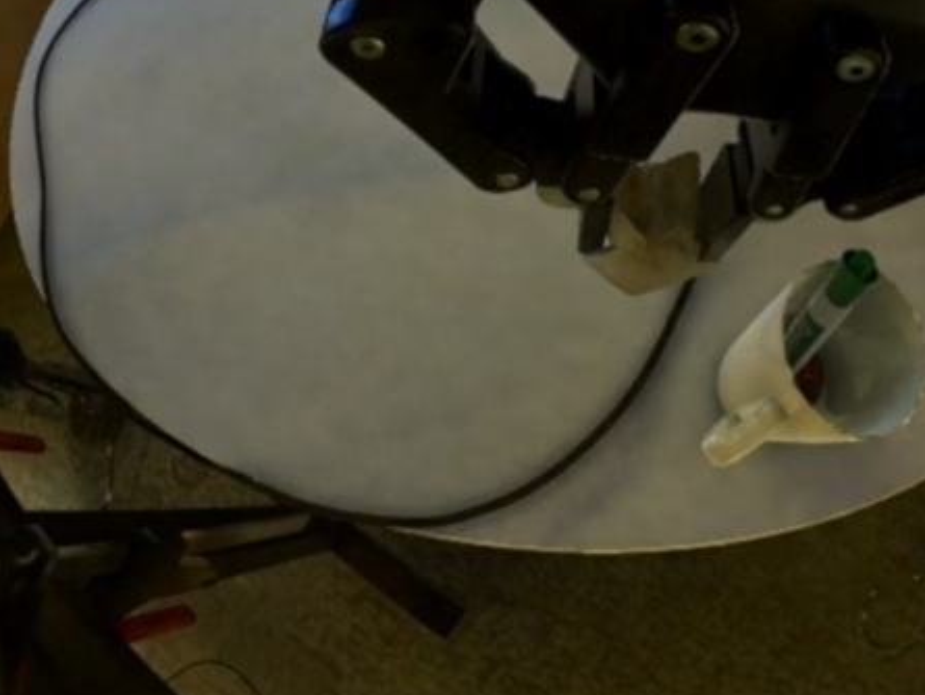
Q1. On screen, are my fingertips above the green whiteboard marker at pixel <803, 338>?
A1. yes

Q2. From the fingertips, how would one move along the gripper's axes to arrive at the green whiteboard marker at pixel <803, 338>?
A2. right by 9.6 cm, down by 1.1 cm and forward by 8.4 cm

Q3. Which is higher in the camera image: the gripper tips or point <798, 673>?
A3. the gripper tips

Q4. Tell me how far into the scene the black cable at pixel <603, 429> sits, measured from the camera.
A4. around 30.0 cm

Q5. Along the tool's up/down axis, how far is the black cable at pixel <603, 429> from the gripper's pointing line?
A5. down by 4.9 cm

